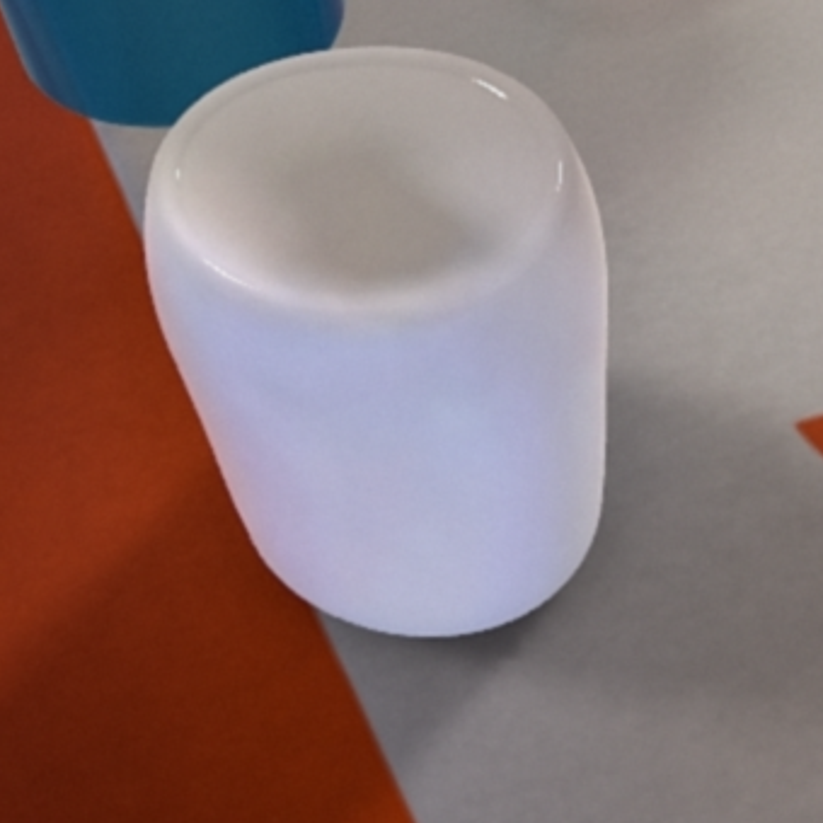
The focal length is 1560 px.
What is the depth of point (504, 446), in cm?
20.6
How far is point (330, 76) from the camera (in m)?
0.21
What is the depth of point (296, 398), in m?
0.20
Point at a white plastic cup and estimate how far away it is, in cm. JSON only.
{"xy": [453, 364], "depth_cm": 19.1}
